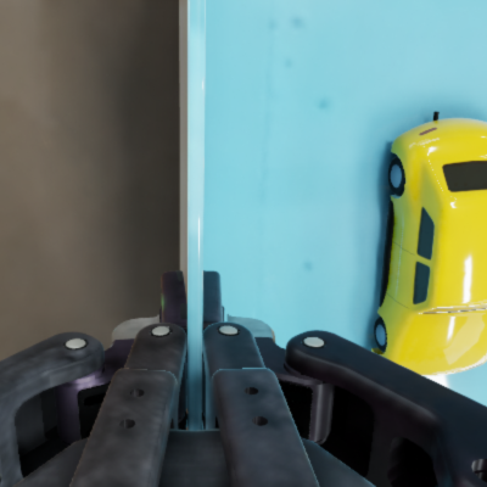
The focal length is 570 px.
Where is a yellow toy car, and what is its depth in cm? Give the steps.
Location: (424, 261)
Opposite edges: (439, 376), (463, 118)
Size in the image = √((463 - 439)² + (376 - 118)²) = 259 px
Actual size ≈ 10.3 cm
Depth = focal length · actual size / size in the image = 570 · 10.3 / 259 = 22.7 cm
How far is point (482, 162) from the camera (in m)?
0.204
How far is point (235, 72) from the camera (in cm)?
20.6
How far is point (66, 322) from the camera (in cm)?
29.3
